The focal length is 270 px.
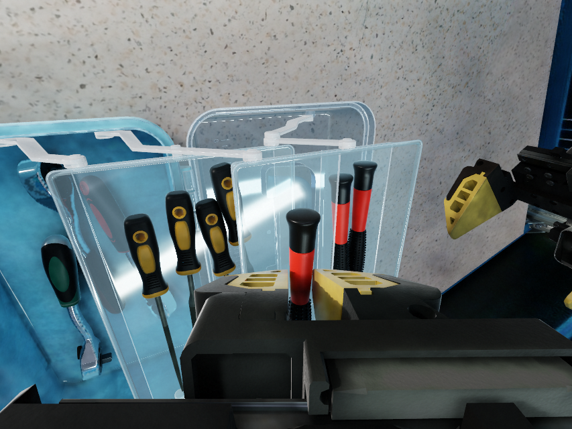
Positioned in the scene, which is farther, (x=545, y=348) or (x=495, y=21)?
(x=495, y=21)

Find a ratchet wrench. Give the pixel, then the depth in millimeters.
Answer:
(66, 279), 216 millimeters

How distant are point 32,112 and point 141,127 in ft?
0.328

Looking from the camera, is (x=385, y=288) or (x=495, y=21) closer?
(x=385, y=288)

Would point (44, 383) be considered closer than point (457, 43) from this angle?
Yes

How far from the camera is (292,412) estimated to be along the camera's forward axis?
0.144 feet

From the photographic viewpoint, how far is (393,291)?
7.3cm

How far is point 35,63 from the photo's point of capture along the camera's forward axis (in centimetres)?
18.0

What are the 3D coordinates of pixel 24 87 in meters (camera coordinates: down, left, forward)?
(-0.087, 0.178, 0.182)

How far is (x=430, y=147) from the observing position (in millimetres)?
367

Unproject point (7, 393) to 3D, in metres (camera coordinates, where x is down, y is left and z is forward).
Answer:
(0.136, 0.211, 0.203)

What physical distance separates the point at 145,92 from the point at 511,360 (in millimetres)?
253

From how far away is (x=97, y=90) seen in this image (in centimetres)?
19.9

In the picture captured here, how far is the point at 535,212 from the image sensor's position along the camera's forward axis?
593 millimetres

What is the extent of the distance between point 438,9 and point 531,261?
1.668 ft

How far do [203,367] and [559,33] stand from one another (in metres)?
0.670

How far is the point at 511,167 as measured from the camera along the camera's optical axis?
0.465m

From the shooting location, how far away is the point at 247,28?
0.225m
